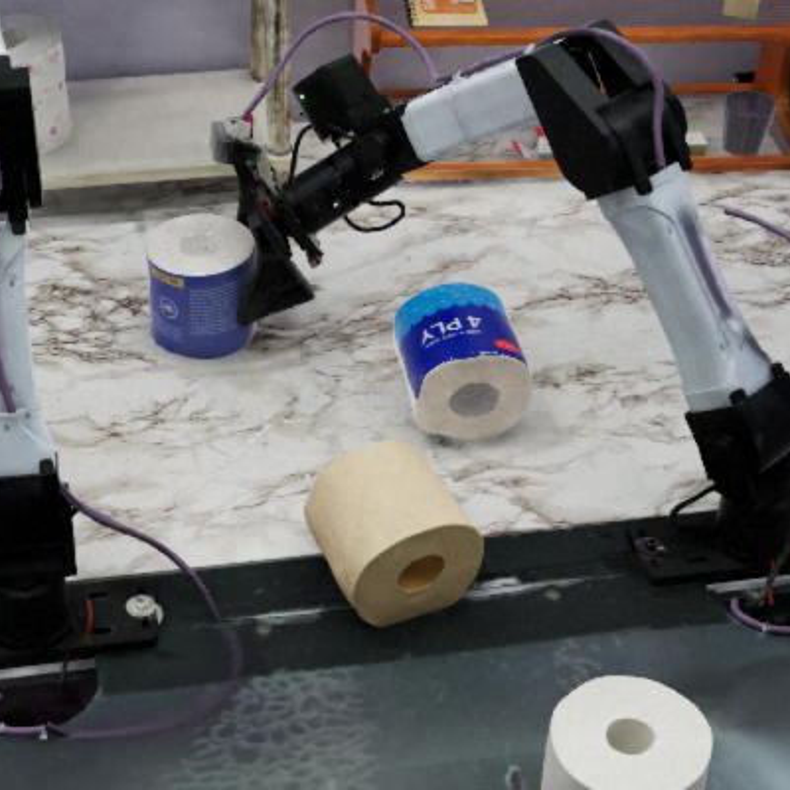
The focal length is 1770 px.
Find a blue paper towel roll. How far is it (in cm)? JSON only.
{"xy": [482, 362], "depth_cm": 156.0}
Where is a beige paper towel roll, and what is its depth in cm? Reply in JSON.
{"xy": [362, 518], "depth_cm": 140.9}
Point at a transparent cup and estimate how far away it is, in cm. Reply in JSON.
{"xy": [755, 113], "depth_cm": 198.5}
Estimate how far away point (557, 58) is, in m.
1.390
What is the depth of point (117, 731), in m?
1.360
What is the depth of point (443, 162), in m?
1.945
